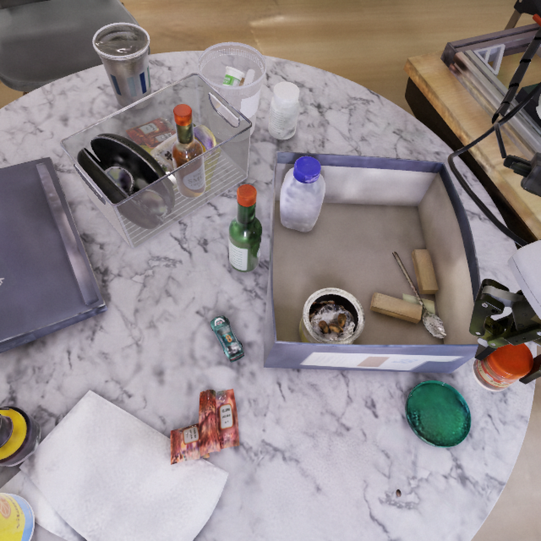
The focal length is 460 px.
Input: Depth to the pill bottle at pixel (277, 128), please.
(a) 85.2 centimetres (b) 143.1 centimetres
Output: (a) 85.2 centimetres
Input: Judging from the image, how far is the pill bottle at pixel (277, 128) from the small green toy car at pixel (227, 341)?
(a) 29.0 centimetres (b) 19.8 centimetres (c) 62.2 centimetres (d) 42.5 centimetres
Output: (d) 42.5 centimetres
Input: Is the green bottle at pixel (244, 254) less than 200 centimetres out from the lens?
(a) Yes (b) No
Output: (a) Yes
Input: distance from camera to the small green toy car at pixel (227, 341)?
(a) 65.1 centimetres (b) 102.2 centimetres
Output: (a) 65.1 centimetres
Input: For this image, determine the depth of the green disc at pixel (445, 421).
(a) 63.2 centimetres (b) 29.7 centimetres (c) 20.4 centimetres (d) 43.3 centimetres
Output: (a) 63.2 centimetres
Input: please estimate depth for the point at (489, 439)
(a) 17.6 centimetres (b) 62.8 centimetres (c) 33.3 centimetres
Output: (b) 62.8 centimetres
